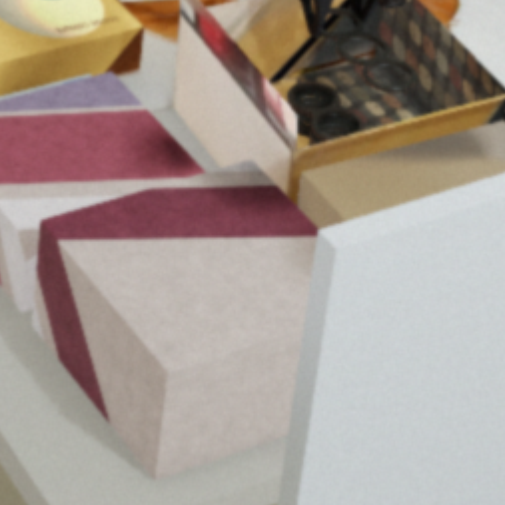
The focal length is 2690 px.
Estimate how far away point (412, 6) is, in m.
2.838
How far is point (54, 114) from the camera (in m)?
2.664
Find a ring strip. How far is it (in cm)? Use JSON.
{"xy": [364, 62], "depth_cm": 270.4}
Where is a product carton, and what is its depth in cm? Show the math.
Location: (44, 200)
Opposite edges: (38, 331), (253, 161)
Span in the image = sqrt((253 - 38)^2 + (331 - 161)^2) = 274 px
Real span ≈ 26.0 cm
Depth = focal length * real span / span in the image = 2690 * 26.0 / 274 = 255.3 cm
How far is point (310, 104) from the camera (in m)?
2.846
